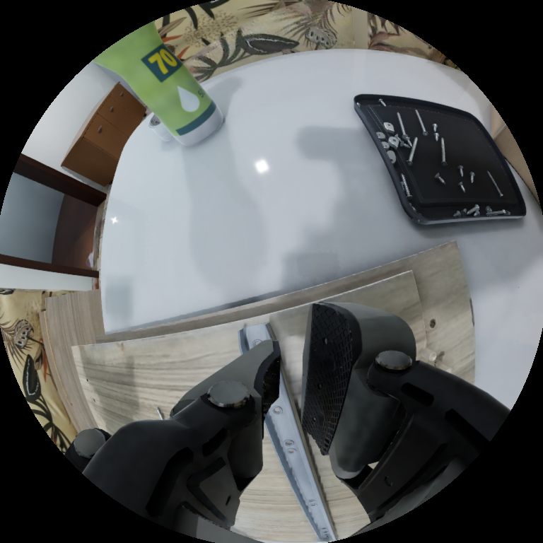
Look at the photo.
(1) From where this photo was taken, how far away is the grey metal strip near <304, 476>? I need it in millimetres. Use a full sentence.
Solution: The estimated depth of the grey metal strip near <304, 476> from the camera is 87 mm.
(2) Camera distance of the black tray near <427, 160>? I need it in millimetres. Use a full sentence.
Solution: The estimated depth of the black tray near <427, 160> from the camera is 116 mm.
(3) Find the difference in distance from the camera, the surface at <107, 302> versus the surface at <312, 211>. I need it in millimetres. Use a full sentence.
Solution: Taking the surface at <312, 211> as the reference, the surface at <107, 302> is farther away by 55 mm.
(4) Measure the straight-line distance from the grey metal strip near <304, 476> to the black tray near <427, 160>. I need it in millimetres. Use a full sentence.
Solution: The real-world distance between the grey metal strip near <304, 476> and the black tray near <427, 160> is approximately 295 mm.
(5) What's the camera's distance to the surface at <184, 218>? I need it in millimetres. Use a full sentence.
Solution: The surface at <184, 218> has a depth from the camera of 176 mm.
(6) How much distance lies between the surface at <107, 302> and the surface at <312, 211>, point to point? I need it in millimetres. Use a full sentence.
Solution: As the crow flies, the surface at <107, 302> to the surface at <312, 211> is 289 mm.
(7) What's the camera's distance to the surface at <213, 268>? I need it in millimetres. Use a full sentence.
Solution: From the viewpoint of this photo, the surface at <213, 268> is 160 mm away.
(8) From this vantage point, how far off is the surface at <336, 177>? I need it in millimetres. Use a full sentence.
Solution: Along the camera's viewing axis, the surface at <336, 177> is 144 mm out.
